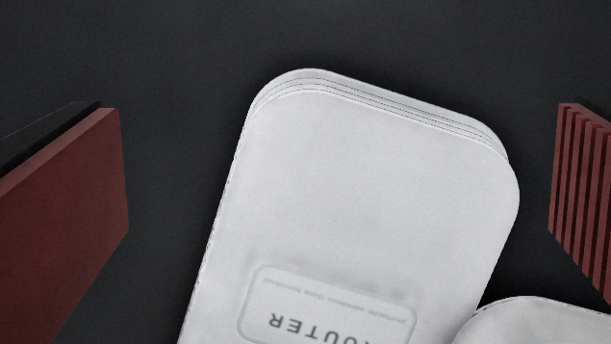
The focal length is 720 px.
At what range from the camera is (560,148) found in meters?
0.114

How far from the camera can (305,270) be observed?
16.5 centimetres

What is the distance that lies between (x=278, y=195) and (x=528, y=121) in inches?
2.43

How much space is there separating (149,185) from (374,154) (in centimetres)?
5.8

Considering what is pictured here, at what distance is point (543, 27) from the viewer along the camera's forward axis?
0.164 meters

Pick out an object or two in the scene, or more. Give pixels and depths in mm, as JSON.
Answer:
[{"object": "white back cover", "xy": [300, 225], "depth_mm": 162}]

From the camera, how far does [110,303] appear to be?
0.187m

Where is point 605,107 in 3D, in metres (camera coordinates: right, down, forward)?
(0.044, -0.009, 0.107)

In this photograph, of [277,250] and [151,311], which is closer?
[277,250]

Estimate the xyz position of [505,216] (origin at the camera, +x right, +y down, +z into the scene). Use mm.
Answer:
(44, 10, 161)

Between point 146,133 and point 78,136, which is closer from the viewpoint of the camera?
point 78,136

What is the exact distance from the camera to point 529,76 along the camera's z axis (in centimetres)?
16.7

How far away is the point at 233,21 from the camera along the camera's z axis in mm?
165

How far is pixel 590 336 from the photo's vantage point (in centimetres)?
15.5

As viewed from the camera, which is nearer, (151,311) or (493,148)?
(493,148)

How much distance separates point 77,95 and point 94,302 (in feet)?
0.177

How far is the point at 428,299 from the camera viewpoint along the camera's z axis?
166mm

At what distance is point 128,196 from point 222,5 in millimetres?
52
